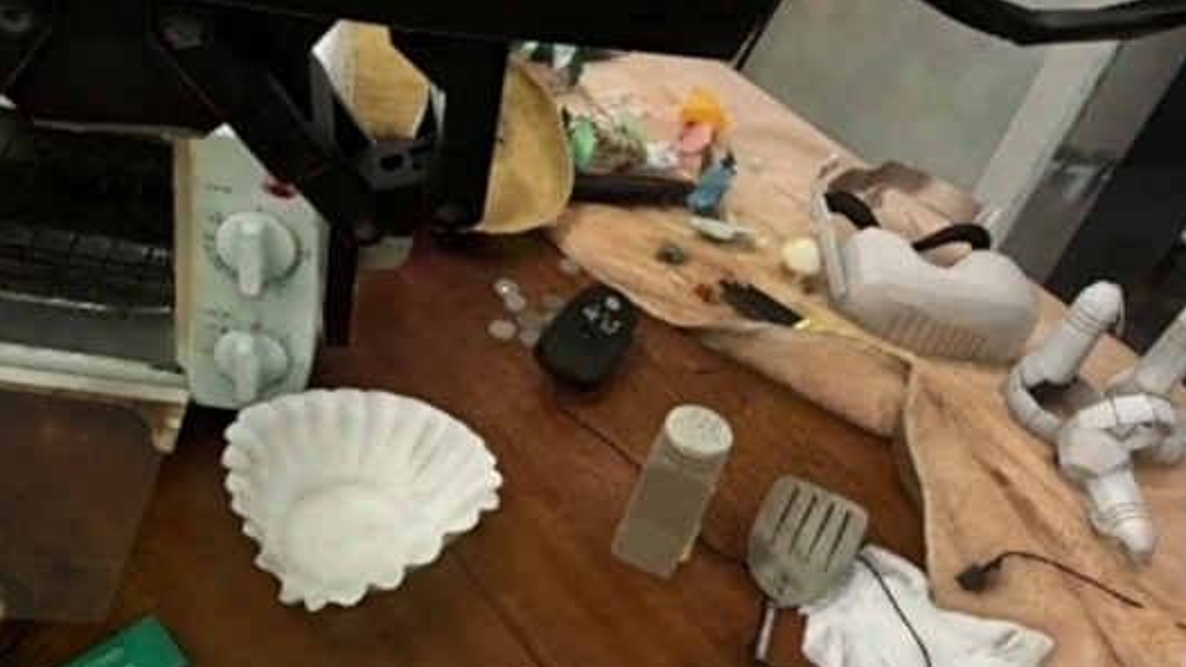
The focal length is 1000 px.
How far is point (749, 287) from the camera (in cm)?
88.7
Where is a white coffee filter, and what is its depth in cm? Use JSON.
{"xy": [404, 465], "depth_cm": 60.9}
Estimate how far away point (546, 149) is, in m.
0.912
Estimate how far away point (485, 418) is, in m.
0.684
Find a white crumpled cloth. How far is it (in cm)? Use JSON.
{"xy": [990, 663], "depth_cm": 60.8}
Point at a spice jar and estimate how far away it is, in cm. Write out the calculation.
Position in the image: (702, 438)
Endpoints: (640, 475), (707, 503)
Size in the image = √((707 − 640)² + (503 − 475)²) = 73 px
Real size ≈ 4.2 cm
Distance from the camera = focal length × real size / size in the image = 1000 × 4.2 / 73 = 57.5 cm
